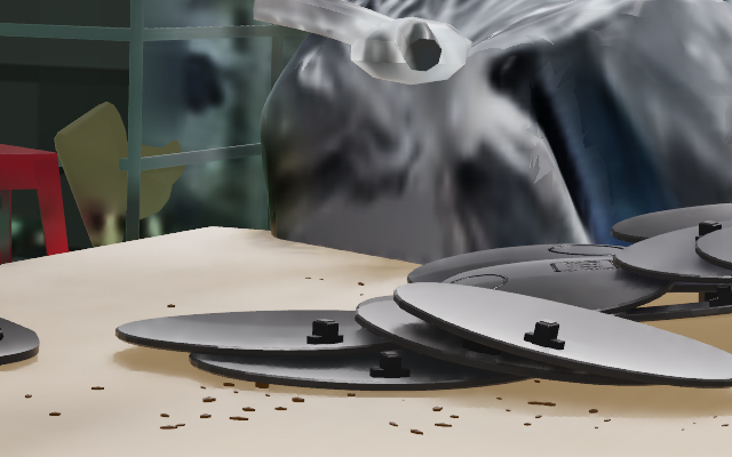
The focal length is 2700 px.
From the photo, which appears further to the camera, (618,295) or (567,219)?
(567,219)

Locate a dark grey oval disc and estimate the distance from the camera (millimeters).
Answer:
[472, 319], 515 millimeters

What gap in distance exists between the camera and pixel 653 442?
0.46m

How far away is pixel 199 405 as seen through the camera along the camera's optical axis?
1.605 ft

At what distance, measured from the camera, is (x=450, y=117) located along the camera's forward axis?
71.4cm

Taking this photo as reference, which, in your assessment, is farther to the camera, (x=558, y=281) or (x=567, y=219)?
(x=567, y=219)

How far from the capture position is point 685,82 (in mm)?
699

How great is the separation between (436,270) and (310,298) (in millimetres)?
37

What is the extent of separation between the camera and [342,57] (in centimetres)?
75.4

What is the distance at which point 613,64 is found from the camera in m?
0.70

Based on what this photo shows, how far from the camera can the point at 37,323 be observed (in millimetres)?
590

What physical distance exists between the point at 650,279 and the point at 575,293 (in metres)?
0.02

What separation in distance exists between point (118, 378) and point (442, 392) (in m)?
0.06

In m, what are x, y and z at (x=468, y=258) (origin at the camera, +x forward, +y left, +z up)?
(0.675, -0.026, -0.008)

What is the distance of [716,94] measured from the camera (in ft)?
2.30

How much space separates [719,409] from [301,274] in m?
0.21

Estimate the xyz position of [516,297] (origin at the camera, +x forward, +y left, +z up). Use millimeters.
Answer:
(543, -30, -14)

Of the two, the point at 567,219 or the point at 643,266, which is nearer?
the point at 643,266
